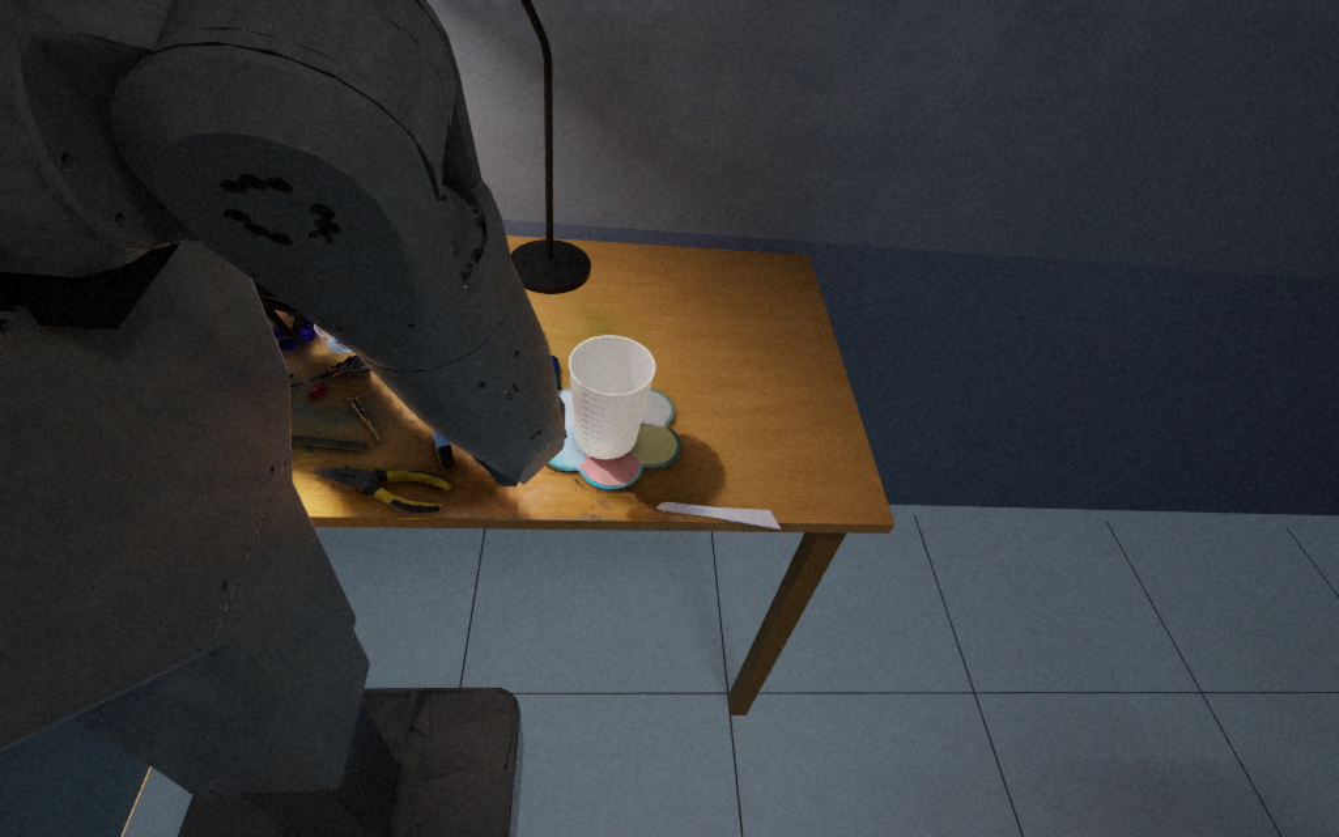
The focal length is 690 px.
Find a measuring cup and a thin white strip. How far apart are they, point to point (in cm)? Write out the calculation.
Measuring cup: pixel (594, 366), depth ≈ 90.6 cm
Thin white strip: pixel (760, 518), depth ≈ 88.8 cm
Offset across the image ≈ 29.0 cm
Depth offset = 90.6 - 88.8 = 1.8 cm
Total distance = √(offset across the image² + depth offset²) = √(29.0² + 1.8²) = 29.1 cm
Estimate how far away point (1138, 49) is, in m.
1.080
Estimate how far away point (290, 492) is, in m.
0.608
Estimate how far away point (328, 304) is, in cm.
34.4
